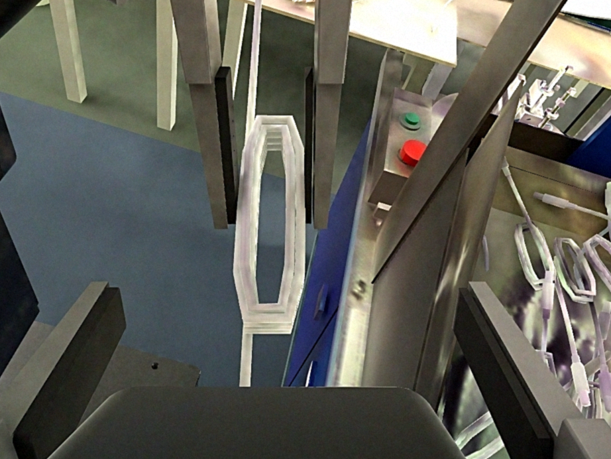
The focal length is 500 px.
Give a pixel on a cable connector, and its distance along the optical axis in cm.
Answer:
[580, 380], 29.5 cm

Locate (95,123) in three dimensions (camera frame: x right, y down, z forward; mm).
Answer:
(-602, -302, 1409)

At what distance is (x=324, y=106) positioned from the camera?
13.2 cm

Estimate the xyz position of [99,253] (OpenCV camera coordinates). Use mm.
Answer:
(-491, 56, 1180)

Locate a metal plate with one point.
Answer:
(428, 177)

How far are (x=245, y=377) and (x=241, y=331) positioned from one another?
1.042m

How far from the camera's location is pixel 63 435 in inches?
3.59

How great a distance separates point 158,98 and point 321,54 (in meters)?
1.355

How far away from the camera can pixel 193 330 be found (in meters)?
1.123

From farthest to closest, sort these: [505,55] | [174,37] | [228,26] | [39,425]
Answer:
[228,26] > [174,37] > [505,55] > [39,425]

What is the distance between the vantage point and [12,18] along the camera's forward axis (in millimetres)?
314

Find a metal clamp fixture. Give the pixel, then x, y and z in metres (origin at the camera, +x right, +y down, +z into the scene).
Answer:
(535, 115), at (0.327, -0.163, 0.710)

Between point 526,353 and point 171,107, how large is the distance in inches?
55.79

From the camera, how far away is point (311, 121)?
0.135 m

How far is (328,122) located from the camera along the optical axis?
13.5 centimetres

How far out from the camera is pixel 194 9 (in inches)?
4.51

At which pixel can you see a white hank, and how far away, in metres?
(266, 316), 0.132 metres

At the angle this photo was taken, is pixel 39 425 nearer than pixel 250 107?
Yes

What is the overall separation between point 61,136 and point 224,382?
32.08 inches

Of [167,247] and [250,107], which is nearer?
[250,107]

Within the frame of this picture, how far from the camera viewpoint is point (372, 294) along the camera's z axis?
1.970ft
